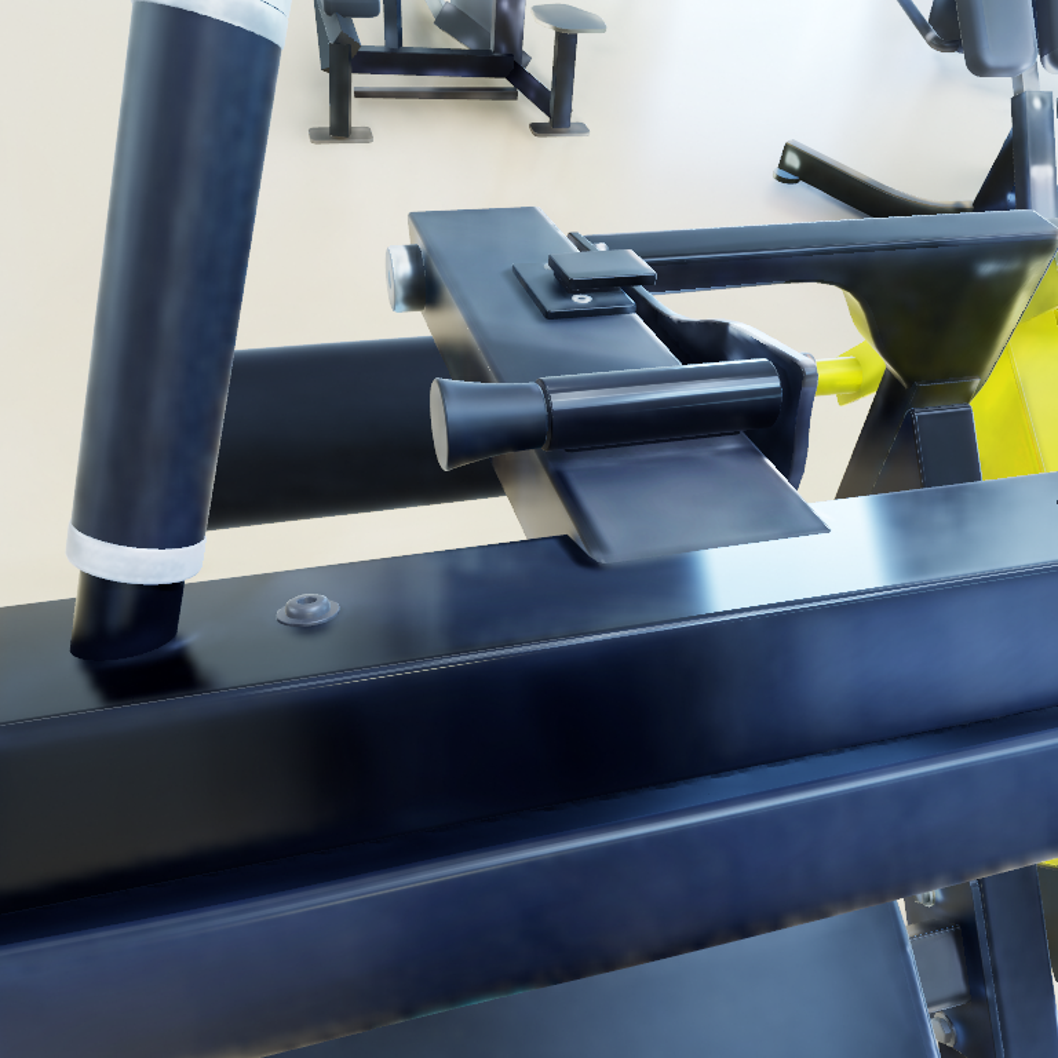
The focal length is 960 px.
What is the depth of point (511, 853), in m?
0.238
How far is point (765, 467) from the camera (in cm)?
33.5
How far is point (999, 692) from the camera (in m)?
0.281
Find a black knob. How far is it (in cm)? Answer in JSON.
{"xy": [514, 427], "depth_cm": 31.6}
